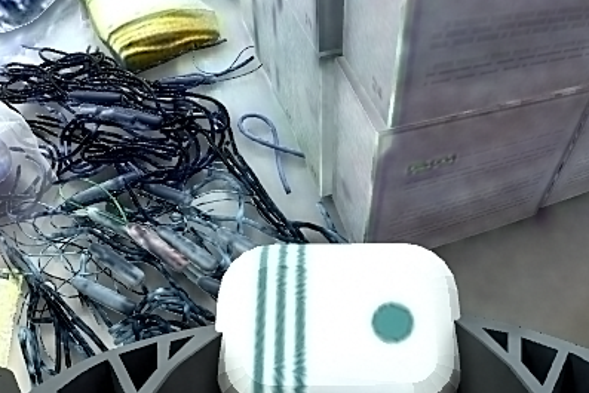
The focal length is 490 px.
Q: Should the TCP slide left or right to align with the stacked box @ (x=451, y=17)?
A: right
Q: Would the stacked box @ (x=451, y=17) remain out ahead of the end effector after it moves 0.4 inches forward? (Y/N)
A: Y
